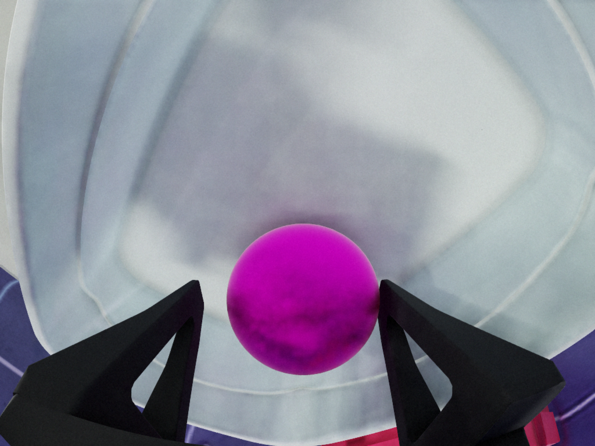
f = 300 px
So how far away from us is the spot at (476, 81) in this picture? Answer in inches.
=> approx. 3.3 in
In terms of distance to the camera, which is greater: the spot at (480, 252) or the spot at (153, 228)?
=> the spot at (153, 228)
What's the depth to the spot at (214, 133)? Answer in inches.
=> approx. 4.2 in
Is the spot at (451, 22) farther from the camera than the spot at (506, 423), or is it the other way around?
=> the spot at (451, 22)
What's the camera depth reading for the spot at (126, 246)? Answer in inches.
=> approx. 5.7 in
